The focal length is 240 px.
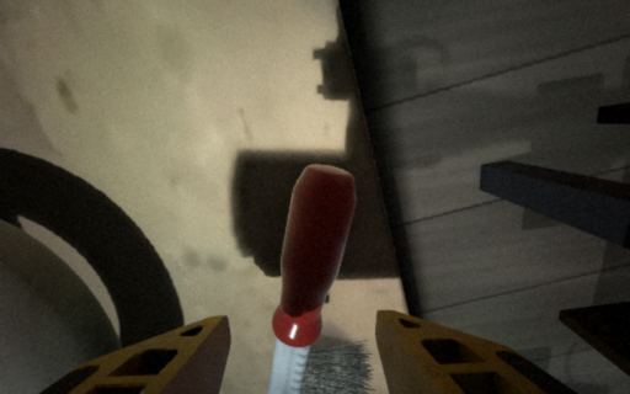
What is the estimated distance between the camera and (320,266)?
0.11 m

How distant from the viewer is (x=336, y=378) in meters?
0.14

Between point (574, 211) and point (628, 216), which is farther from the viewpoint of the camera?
point (574, 211)

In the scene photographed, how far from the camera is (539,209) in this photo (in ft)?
0.94

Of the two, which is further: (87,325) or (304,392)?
(304,392)

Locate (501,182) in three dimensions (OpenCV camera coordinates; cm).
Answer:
(26.5, -2.0, 34.2)

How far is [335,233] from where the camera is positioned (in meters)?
0.11

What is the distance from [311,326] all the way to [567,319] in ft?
1.98

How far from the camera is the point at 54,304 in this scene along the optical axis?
0.10 metres

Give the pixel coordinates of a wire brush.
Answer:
(304, 273)

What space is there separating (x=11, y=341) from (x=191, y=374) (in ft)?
0.28

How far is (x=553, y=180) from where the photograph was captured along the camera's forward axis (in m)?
0.27

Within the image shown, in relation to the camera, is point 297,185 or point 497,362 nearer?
point 497,362

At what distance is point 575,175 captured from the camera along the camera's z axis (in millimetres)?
276

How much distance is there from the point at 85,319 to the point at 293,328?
0.303ft

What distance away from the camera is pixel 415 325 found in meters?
0.07

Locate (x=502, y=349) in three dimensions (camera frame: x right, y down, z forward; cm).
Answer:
(4.7, 3.8, 6.0)

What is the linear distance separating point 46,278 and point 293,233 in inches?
4.02
